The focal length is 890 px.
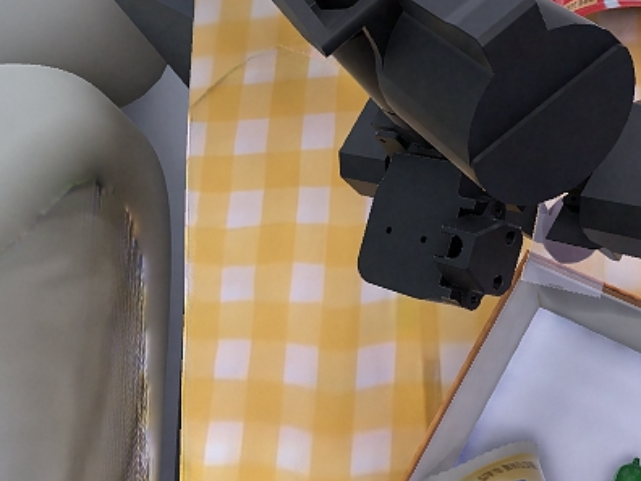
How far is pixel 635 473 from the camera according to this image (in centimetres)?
52.0

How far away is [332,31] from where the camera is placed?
0.284m

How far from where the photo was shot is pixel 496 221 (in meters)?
0.345

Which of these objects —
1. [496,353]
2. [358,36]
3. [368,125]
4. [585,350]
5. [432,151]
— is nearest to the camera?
[358,36]

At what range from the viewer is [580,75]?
0.262 meters

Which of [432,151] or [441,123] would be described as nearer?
[441,123]

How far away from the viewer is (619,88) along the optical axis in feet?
0.884

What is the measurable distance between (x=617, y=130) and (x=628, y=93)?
12 millimetres

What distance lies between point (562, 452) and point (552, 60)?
1.186 feet

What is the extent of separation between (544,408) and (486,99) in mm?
360

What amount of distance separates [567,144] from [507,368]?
33.3 centimetres

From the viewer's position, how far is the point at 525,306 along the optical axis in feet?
1.807

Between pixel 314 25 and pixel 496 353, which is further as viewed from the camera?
pixel 496 353

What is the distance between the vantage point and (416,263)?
36.5 centimetres

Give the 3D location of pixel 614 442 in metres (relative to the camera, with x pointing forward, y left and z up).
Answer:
(0.548, -0.182, -0.126)

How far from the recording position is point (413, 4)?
27.3 centimetres

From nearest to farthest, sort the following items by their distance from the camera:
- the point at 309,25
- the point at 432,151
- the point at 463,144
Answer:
the point at 463,144, the point at 309,25, the point at 432,151

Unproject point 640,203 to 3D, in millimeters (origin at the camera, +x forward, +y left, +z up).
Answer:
(334, -119, 14)

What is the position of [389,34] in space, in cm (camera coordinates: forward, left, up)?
(29.2, -2.2, 6.6)

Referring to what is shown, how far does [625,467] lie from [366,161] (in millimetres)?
250

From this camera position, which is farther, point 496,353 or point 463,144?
point 496,353

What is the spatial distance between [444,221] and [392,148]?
0.144 feet

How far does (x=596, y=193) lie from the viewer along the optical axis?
1.143 feet
